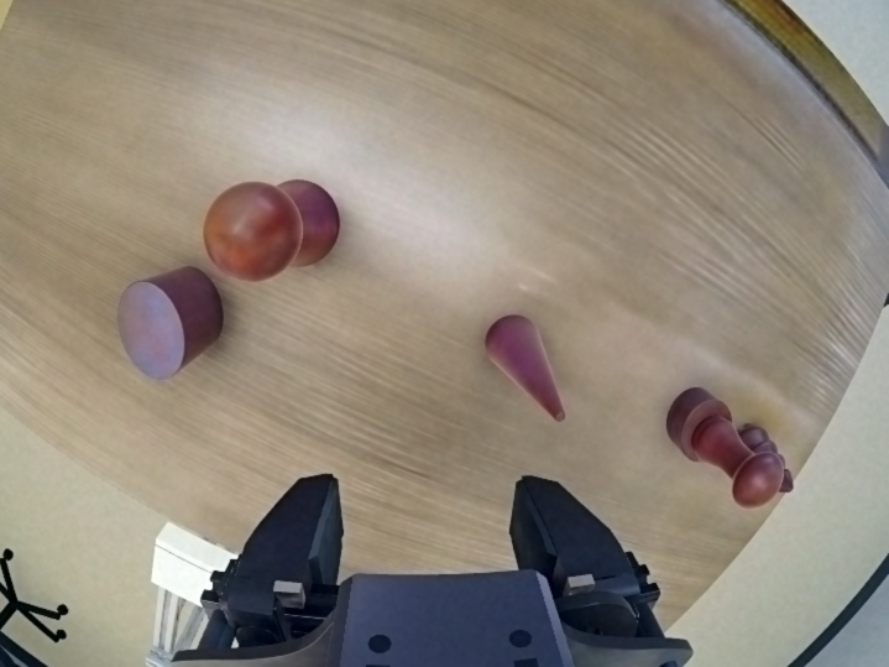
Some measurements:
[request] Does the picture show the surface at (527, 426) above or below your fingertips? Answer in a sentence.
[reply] In the picture, the surface at (527, 426) is above the fingertips.
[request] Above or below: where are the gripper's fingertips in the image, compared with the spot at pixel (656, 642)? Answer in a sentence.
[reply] In the image, the gripper's fingertips are above the spot at pixel (656, 642).
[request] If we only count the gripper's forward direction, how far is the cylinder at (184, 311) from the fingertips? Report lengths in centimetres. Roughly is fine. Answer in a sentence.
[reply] Looking down the gripper's axis, the fingertips are behind the cylinder at (184, 311) by 5 cm.
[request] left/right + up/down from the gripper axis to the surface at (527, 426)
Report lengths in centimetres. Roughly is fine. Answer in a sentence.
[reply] To center the surface at (527, 426) on the tool axis, the gripper moves 5 cm to the right and 2 cm down.
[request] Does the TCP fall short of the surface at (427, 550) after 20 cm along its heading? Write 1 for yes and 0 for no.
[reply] 0
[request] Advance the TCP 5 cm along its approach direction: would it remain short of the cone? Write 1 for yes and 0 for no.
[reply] 0
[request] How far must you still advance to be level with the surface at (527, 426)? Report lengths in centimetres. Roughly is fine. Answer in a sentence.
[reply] Moving straight along its axis, the tool tip reaches the level of the surface at (527, 426) after 9 cm.
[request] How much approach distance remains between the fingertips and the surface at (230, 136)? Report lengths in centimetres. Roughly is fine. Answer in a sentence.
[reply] For the fingertips to be even with the surface at (230, 136), the arm must advance 9 cm.
